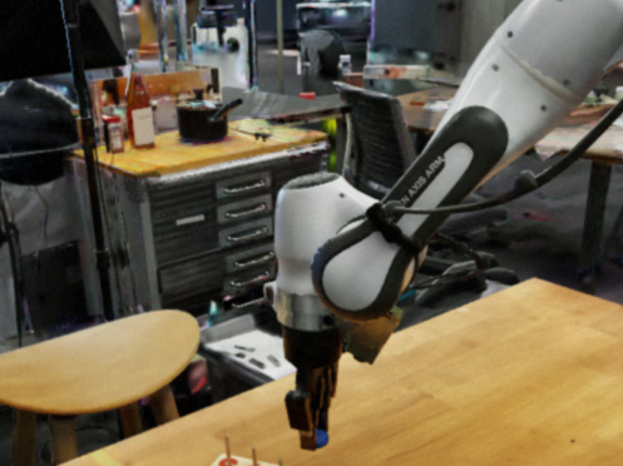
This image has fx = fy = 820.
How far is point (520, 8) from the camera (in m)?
0.777
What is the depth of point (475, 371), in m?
1.439
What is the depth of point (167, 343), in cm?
147.4
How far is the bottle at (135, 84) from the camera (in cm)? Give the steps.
Real span ≈ 28.0 cm
Edge pixels: (132, 50), (142, 147)
Apparent span = sqrt((142 - 132)^2 + (147 - 50)^2) = 98 px
Depth = focal length * real span / apparent span = 820 * 28.0 / 98 = 234.3 cm
